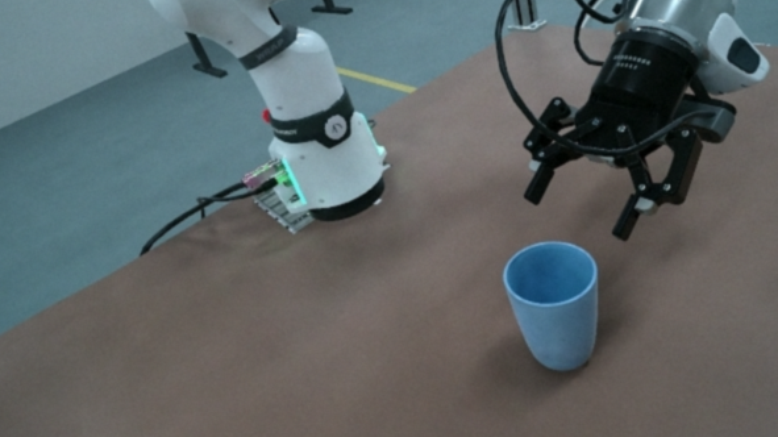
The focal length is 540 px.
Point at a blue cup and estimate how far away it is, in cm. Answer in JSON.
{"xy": [552, 329], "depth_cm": 45.4}
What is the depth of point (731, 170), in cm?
66.4
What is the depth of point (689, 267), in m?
0.561
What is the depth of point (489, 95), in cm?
101.8
